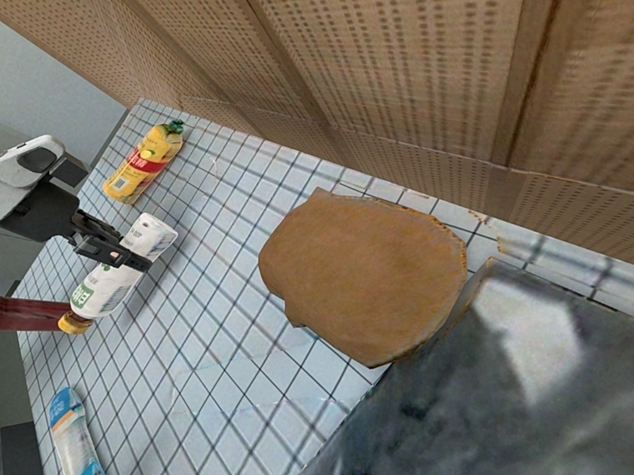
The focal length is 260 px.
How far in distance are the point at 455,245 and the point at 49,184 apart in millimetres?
484

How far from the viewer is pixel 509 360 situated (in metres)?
0.209

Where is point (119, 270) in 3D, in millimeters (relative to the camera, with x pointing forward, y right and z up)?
(411, -307, -52)

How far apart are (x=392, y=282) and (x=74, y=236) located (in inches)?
16.01

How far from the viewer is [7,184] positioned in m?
0.291

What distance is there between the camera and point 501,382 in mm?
207

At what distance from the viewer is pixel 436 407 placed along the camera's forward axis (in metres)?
0.221

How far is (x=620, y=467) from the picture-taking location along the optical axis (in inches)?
6.63

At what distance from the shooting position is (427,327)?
23.0 cm

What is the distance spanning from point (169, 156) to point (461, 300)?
2.059 ft

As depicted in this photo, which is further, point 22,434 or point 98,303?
point 22,434

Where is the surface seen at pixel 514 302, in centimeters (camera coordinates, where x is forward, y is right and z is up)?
(22.6, 16.9, -5.5)

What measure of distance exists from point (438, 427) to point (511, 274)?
14.6cm

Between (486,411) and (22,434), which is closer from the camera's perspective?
(486,411)

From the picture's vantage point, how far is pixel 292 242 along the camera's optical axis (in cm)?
28.1

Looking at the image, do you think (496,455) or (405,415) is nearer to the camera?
(496,455)

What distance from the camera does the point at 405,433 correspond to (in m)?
0.225
